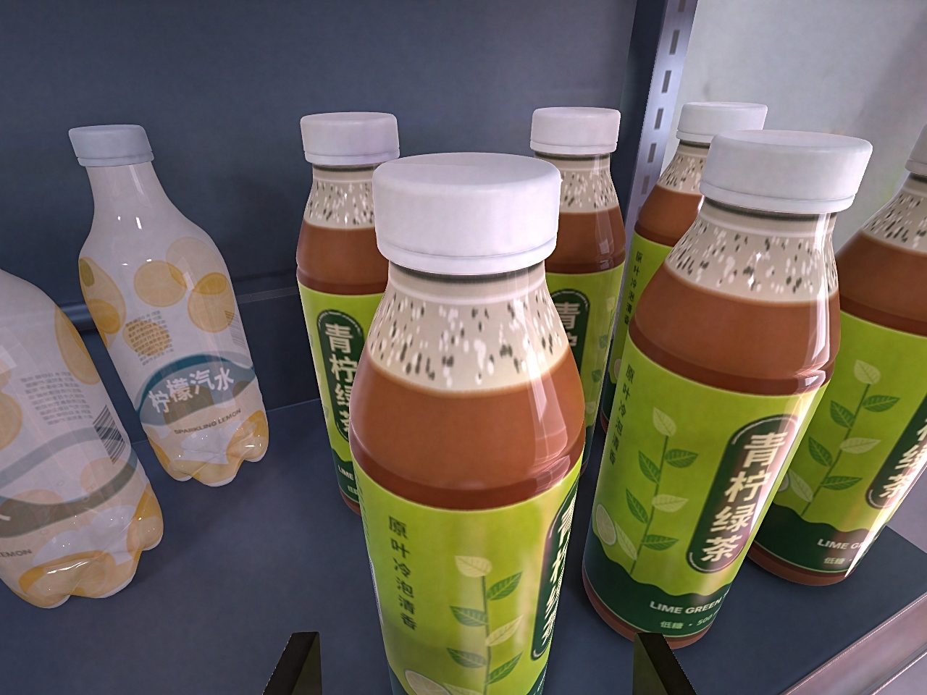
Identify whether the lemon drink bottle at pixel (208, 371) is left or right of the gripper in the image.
left
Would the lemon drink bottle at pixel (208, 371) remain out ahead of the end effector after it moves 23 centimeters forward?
No.
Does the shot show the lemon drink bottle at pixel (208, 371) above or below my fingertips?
Above.
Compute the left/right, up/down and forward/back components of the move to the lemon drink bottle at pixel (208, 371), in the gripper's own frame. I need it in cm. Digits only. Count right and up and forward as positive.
[-14.3, 5.5, 12.4]
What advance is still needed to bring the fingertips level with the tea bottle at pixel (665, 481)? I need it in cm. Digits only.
2.8
